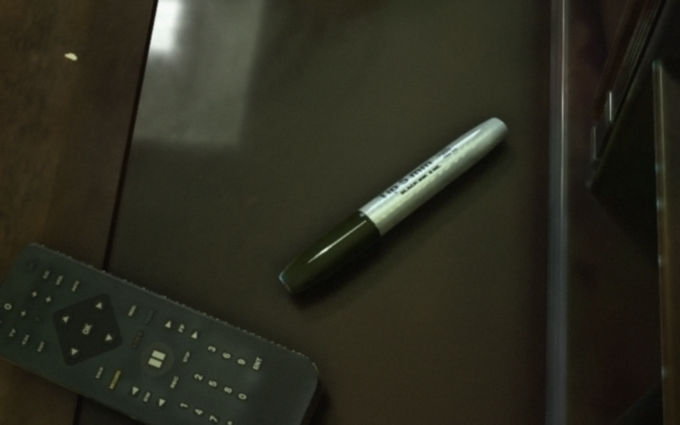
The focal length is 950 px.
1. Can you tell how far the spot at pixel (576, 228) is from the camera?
18.2 inches
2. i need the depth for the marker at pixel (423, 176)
18.3 inches
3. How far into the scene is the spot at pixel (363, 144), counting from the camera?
19.5 inches
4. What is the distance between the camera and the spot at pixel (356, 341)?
17.9 inches
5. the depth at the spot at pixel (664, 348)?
12.2 inches
